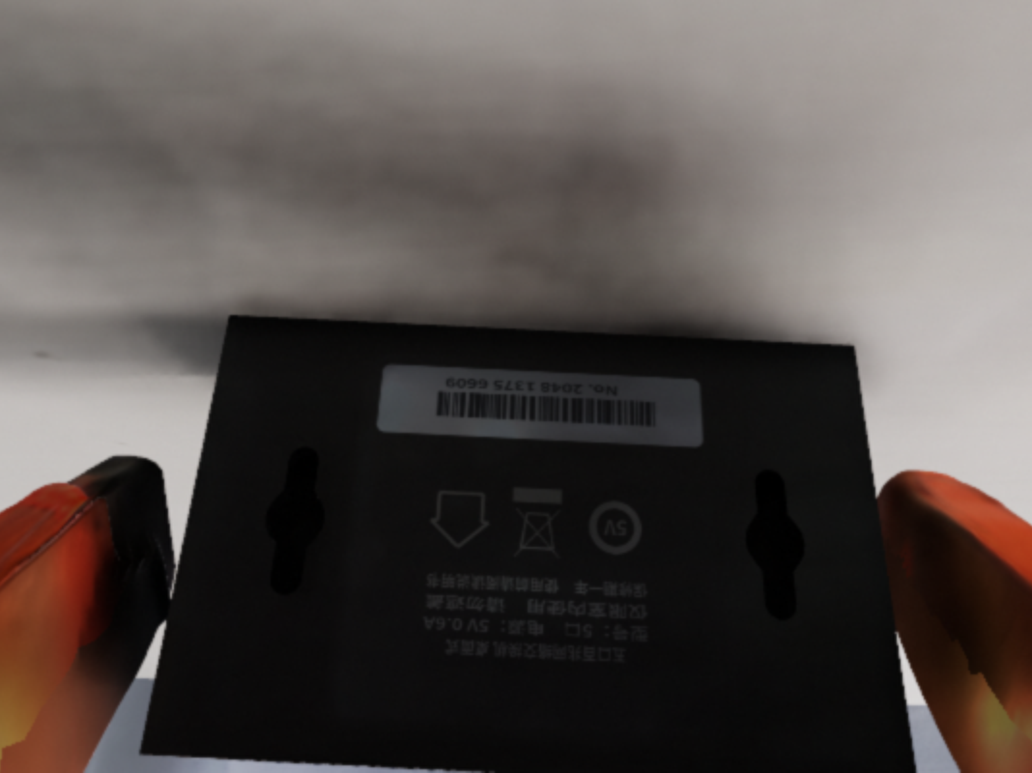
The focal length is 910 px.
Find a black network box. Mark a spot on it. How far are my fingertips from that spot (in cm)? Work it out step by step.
Where the fingertips would meet: at (529, 517), depth ~ 12.4 cm
Black network box: at (321, 518), depth ~ 11.1 cm
Forward = object depth - fingertip depth = 11.1 - 12.4 = -1.3 cm
Right of the fingertips ~ -2.6 cm
Down from the fingertips ~ -0.3 cm
Distance = sqrt(forward**2 + right**2 + down**2) = sqrt((-1.3)**2 + (-2.6)**2 + (-0.3)**2) = 2.9 cm
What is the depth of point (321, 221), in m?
0.10
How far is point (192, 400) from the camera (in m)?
0.15
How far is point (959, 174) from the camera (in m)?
0.09
